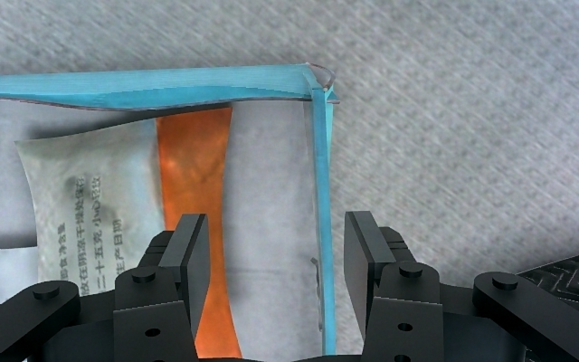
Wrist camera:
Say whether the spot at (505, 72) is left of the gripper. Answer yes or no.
No.

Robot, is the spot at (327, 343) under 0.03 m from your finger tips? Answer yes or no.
No.

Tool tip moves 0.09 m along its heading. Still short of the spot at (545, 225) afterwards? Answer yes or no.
Yes.

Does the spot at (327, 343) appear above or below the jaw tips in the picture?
Below.

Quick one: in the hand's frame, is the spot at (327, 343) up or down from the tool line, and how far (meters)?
0.044 m down.

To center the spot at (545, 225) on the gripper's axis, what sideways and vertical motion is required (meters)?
0.142 m right, then 0.044 m down.

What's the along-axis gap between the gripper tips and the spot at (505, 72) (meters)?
0.125 m.

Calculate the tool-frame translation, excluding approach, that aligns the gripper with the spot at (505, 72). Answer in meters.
0.112 m right, then 0.035 m up.

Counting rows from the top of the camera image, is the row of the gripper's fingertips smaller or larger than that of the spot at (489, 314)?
Smaller.

